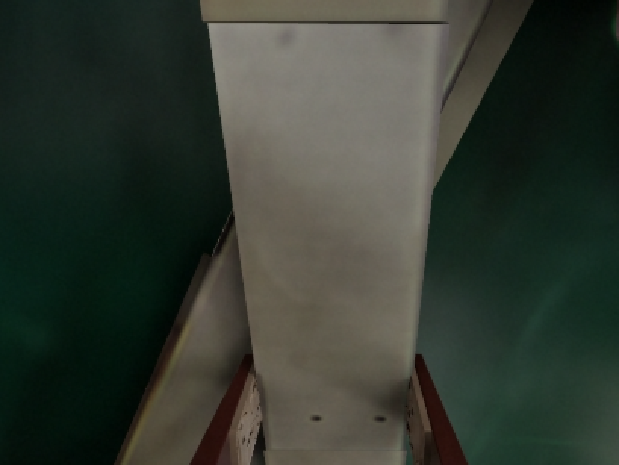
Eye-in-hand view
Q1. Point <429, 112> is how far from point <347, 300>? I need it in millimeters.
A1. about 58 mm

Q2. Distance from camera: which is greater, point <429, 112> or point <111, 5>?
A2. point <111, 5>

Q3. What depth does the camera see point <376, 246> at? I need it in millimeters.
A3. about 127 mm

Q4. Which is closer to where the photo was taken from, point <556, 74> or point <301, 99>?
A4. point <301, 99>

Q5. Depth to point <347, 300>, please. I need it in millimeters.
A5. about 137 mm

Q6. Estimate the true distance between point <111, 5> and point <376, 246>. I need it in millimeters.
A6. about 150 mm

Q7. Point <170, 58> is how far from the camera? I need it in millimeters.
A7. about 204 mm

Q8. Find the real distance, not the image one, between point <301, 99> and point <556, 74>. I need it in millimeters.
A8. about 205 mm

